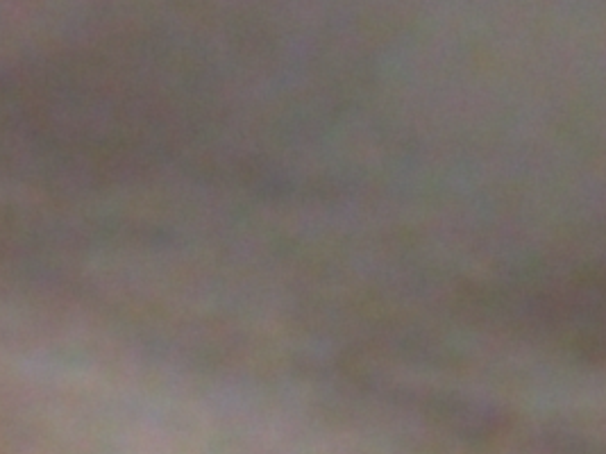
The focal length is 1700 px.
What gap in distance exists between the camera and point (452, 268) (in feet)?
0.236

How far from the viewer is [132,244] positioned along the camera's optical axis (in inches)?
3.03

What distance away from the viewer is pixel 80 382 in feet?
0.307

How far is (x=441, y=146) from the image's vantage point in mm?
63

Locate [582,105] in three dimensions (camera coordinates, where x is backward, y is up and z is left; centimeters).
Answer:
(-5.9, 0.4, -1.0)

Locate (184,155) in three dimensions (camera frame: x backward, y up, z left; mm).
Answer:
(-69, 3, 5)

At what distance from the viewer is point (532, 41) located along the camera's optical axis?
0.056 m

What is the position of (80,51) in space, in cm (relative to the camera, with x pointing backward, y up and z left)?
(-6.3, 0.7, 0.8)

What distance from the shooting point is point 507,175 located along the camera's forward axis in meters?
0.064

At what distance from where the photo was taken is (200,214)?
0.239ft

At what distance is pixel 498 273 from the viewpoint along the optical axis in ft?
0.234

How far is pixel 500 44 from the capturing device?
0.057 metres

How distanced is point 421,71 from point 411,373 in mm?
26
